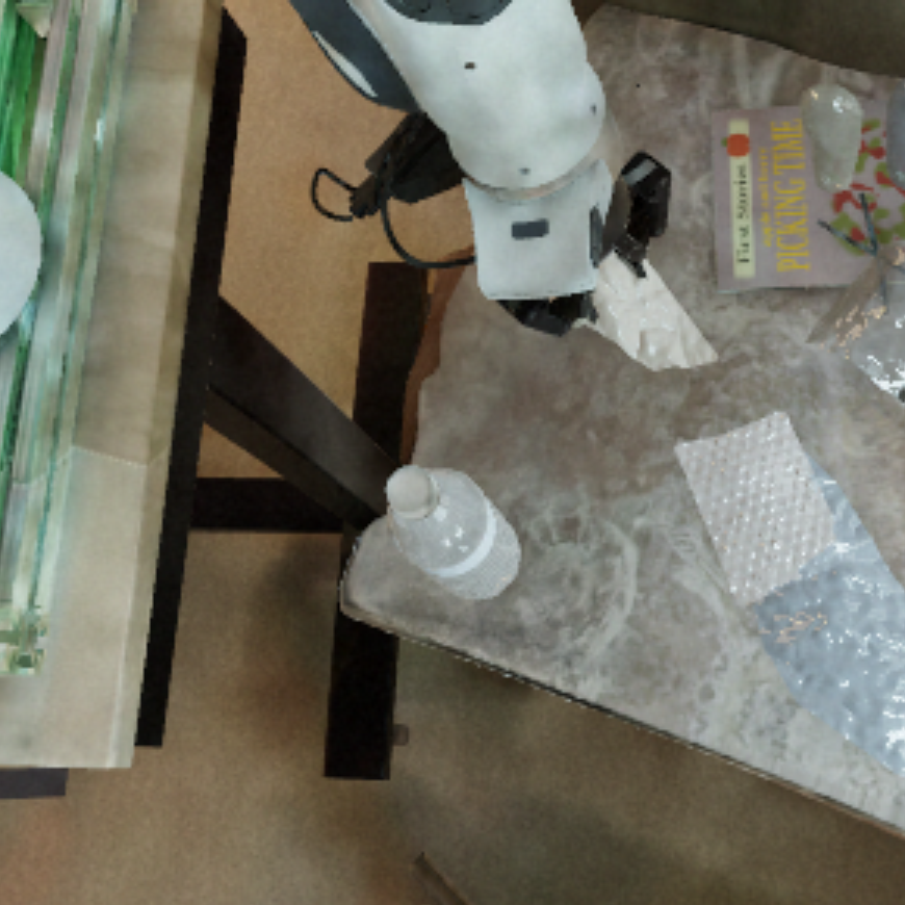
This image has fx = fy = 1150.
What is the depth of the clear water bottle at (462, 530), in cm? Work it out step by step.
Actual size ≈ 6.0 cm
Edges: (423, 570), (491, 502)
Size in pixels = √((491 - 423)² + (570 - 502)²) = 96 px
Distance from the camera = focal length · actual size / size in pixels = 1150 · 6.0 / 96 = 71.9 cm
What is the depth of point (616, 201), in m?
0.682
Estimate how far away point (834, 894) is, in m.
1.301
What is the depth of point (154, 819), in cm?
142.9
